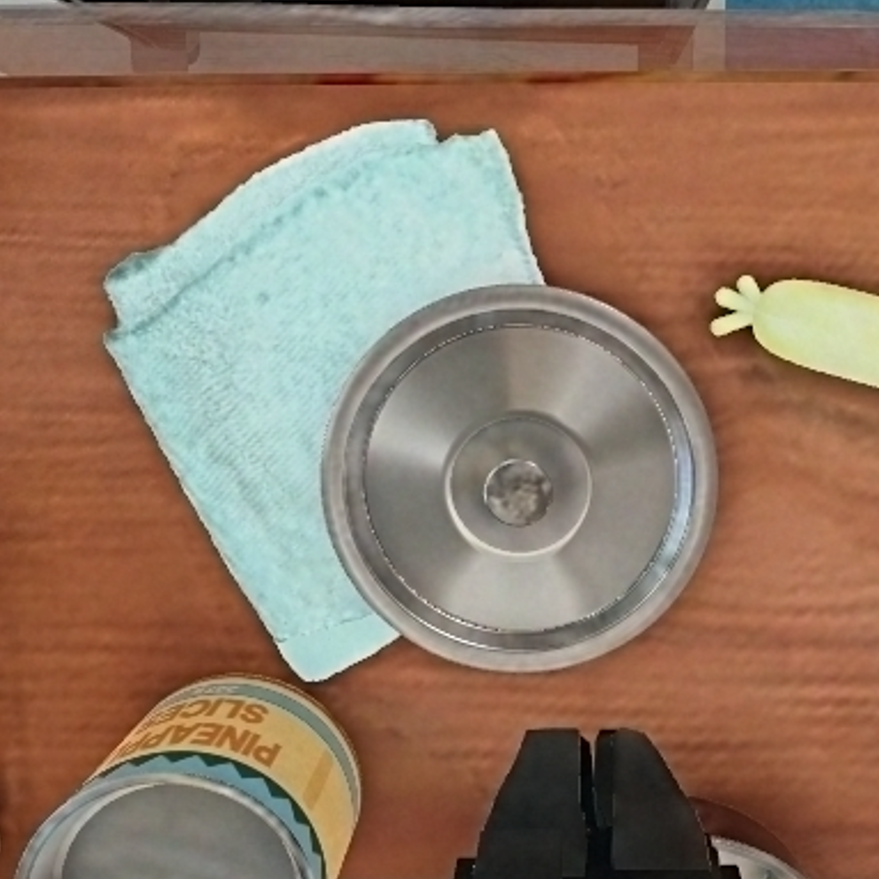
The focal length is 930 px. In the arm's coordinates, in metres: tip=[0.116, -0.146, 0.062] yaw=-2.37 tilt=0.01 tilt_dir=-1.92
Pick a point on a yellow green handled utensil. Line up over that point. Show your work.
Yellow green handled utensil: at (831, 331)
Where the gripper would land: (584, 651)
Offset right in the image ≈ 0.057 m
Offset up in the image ≈ 0.084 m
Image right, in the arm's axes = (cos(yaw), sin(yaw)) = (cos(-2.37), sin(-2.37)) = (-0.717, -0.697)
Image up, in the arm's axes = (-sin(yaw), cos(yaw)) = (0.697, -0.717)
Move = offset right * image right + offset up * image up = 0.057 * (-0.717, -0.697) + 0.084 * (0.697, -0.717) = (0.018, -0.100) m
Target = tip + move = (0.116, -0.146) + (0.018, -0.100) = (0.134, -0.246) m
Length of the move = sqrt(0.018^2 + (-0.100)^2) = 0.102 m
Lined up already (within 0.02 m)? 0.102 >= 0.02, so no
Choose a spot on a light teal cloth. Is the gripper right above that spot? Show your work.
Light teal cloth: at (345, 232)
Where the gripper would land: (584, 651)
Offset right in the image ≈ -0.059 m
Offset up in the image ≈ 0.107 m
Image right, in the arm's axes = (cos(yaw), sin(yaw)) = (cos(-2.37), sin(-2.37)) = (-0.717, -0.697)
Image up, in the arm's axes = (-sin(yaw), cos(yaw)) = (0.697, -0.717)
Move = offset right * image right + offset up * image up = -0.059 * (-0.717, -0.697) + 0.107 * (0.697, -0.717) = (0.117, -0.036) m
Target = tip + move = (0.116, -0.146) + (0.117, -0.036) = (0.233, -0.182) m
Length of the move = sqrt(0.117^2 + (-0.036)^2) = 0.122 m
Lined up (within 0.02 m)? 0.122 >= 0.02, so no
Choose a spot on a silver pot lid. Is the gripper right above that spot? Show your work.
Silver pot lid: at (506, 437)
Where the gripper would land: (584, 651)
Offset right in the image ≈ -0.020 m
Offset up in the image ≈ 0.057 m
Image right, in the arm's axes = (cos(yaw), sin(yaw)) = (cos(-2.37), sin(-2.37)) = (-0.717, -0.697)
Image up, in the arm's axes = (-sin(yaw), cos(yaw)) = (0.697, -0.717)
Move = offset right * image right + offset up * image up = -0.020 * (-0.717, -0.697) + 0.057 * (0.697, -0.717) = (0.054, -0.027) m
Target = tip + move = (0.116, -0.146) + (0.054, -0.027) = (0.170, -0.173) m
Length of the move = sqrt(0.054^2 + (-0.027)^2) = 0.060 m
Lined up (within 0.02 m)? 0.060 >= 0.02, so no
